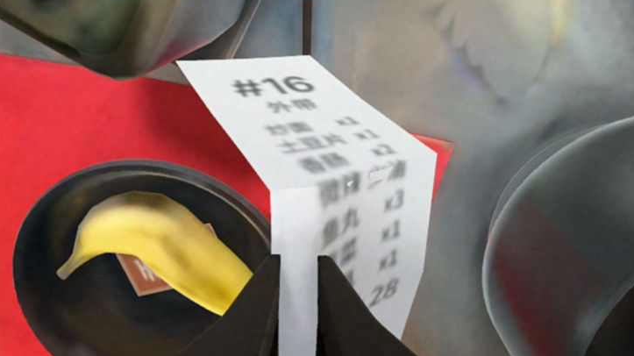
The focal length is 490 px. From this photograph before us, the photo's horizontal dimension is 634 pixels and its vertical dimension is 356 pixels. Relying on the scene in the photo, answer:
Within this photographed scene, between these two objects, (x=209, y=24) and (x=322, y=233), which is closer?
(x=322, y=233)

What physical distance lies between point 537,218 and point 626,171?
0.049 m

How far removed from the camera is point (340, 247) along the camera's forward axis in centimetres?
12.9

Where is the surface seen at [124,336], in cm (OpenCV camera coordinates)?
(-15.7, 12.9, 40.0)

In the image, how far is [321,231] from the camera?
0.116 m

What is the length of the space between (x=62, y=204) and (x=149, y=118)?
83 mm

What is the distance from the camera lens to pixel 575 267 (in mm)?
240

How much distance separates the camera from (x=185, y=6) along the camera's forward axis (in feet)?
0.564

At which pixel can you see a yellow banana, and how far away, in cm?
[197,276], 35.2 cm

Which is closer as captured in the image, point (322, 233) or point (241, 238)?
point (322, 233)

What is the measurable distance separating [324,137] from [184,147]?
23.2cm

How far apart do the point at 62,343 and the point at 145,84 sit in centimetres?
20.3

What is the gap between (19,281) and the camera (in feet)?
1.109

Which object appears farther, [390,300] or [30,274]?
[30,274]

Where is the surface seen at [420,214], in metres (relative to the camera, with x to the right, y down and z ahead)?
(0.032, 0.011, 0.154)

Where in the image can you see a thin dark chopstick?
(304, 2)

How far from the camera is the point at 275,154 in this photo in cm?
13.3

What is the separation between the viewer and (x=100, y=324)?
392 millimetres

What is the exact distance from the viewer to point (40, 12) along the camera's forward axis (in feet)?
0.510
